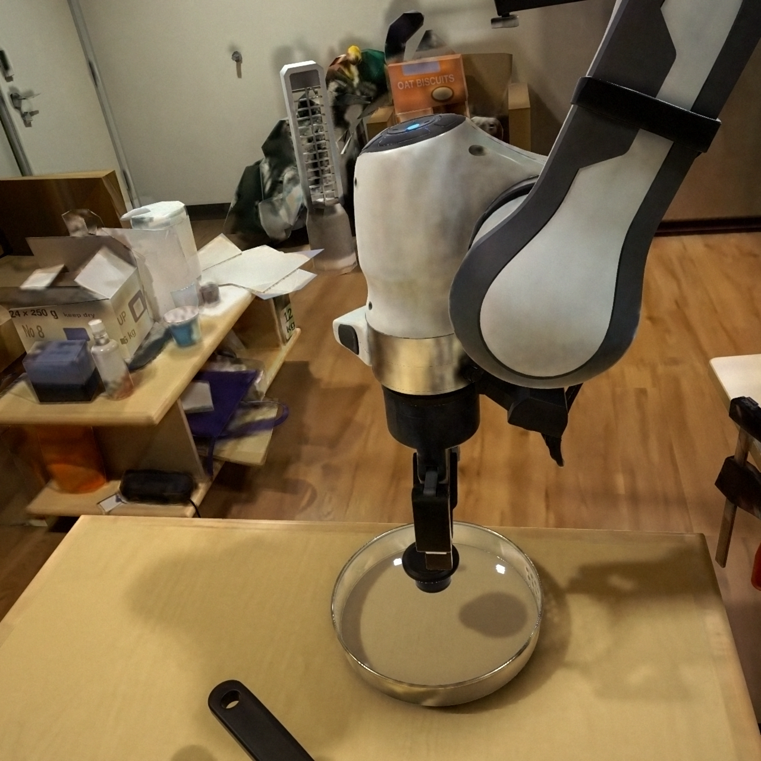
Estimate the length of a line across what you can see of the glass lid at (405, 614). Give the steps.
Real size ≈ 20.0 cm
Edges: (331, 619), (543, 607)
Apparent size = √((543 - 331)² + (619 - 607)²) = 212 px
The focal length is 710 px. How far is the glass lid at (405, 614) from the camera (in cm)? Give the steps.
Depth = focal length · real size / apparent size = 710 · 20.0 / 212 = 67.0 cm
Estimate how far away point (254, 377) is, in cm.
221.9
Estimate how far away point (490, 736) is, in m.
0.598
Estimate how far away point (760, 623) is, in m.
1.541
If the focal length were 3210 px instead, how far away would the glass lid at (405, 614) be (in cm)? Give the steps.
Depth = focal length · real size / apparent size = 3210 · 20.0 / 212 = 302.8 cm
